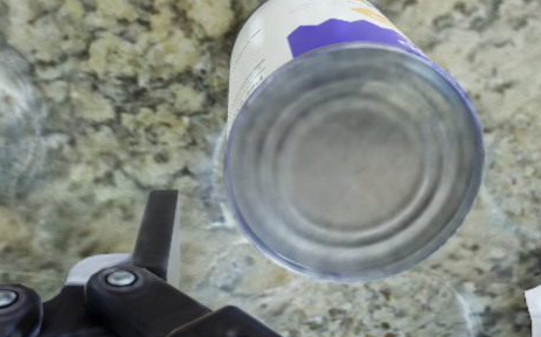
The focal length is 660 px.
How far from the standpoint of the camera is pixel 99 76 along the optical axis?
0.289 meters

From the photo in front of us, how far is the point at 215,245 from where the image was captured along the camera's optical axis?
0.325 meters

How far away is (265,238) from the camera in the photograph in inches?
7.92

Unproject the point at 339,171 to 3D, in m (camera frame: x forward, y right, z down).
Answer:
(0.193, 0.020, 0.001)

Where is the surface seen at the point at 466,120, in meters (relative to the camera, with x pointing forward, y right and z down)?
(0.189, 0.056, -0.014)

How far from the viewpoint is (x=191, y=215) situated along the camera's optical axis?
318mm

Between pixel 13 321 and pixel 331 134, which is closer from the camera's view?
pixel 13 321

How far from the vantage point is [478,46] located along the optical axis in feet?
0.953

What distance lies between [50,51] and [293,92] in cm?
14.5

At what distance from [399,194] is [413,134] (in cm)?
1.9

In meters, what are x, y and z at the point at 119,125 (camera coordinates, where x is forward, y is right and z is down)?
(0.298, -0.068, -0.019)

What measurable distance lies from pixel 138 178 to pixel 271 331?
22.6 cm

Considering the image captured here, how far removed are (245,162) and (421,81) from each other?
5.4cm

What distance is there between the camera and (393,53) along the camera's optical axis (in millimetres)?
180

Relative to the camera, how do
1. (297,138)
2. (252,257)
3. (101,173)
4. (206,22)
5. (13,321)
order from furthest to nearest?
(252,257) > (101,173) > (206,22) > (297,138) > (13,321)

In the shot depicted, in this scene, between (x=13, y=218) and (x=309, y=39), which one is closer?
(x=309, y=39)

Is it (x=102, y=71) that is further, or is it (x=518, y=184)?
(x=518, y=184)

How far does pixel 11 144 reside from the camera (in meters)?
0.299

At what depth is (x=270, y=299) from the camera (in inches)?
13.34

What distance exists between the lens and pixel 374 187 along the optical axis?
196mm

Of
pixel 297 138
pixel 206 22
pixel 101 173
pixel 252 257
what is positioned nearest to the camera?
pixel 297 138

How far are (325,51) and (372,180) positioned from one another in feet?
0.140

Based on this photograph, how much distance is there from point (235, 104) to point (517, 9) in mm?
152
